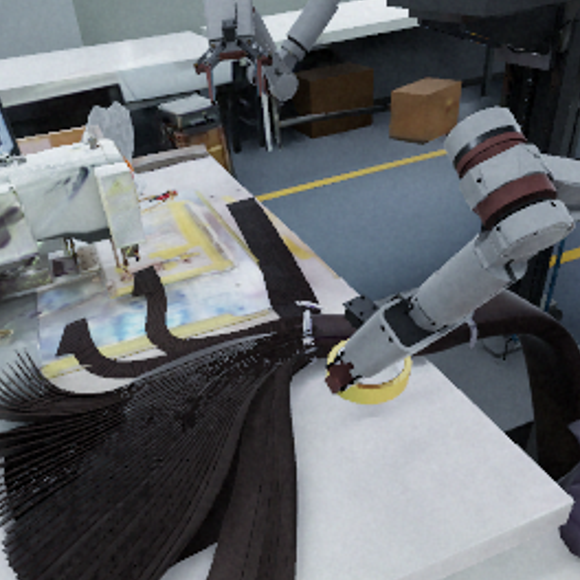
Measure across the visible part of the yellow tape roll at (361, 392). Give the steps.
Actual span ≈ 7.3 cm
Opposite edges: (352, 401), (410, 373)
Apparent span = sqrt((410 - 352)^2 + (401 - 373)^2) = 64 px
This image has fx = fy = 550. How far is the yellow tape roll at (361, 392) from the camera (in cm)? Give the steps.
Depth = focal length * actual span / apparent span = 550 * 7.3 / 64 = 62.7 cm
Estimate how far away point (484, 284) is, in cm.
37.6
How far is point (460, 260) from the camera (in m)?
0.387
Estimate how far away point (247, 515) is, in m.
0.581
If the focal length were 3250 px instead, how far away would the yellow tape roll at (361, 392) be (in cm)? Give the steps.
Depth = focal length * actual span / apparent span = 3250 * 7.3 / 64 = 370.7 cm
